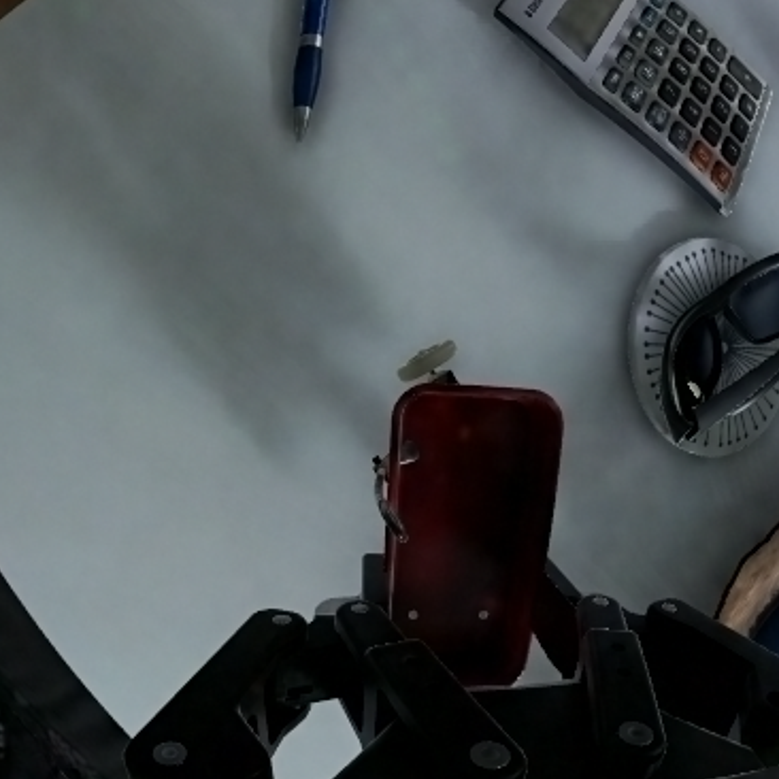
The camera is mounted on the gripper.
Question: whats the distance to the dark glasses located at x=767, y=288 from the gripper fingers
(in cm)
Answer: 20.0cm

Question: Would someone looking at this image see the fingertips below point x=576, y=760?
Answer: No

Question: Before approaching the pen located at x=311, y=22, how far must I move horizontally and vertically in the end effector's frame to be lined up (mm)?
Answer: Left 51mm; up 216mm

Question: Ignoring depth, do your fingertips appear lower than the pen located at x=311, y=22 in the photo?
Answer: Yes

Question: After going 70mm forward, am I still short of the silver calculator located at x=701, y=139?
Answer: No

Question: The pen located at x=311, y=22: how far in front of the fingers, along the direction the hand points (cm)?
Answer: 3.6cm

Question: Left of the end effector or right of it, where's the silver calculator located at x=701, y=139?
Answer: Right

